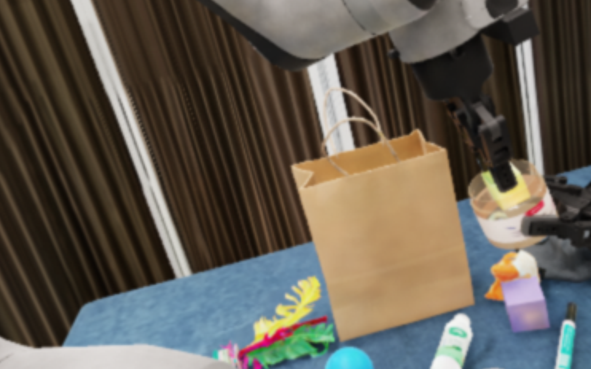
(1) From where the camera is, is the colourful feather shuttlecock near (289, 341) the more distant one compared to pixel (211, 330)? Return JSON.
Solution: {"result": false}
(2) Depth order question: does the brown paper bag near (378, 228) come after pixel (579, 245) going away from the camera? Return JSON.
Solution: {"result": true}
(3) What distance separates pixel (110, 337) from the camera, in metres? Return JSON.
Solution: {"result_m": 1.04}
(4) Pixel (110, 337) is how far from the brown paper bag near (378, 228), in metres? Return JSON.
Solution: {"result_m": 0.55}
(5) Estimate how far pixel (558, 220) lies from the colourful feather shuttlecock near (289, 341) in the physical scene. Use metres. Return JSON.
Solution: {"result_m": 0.44}
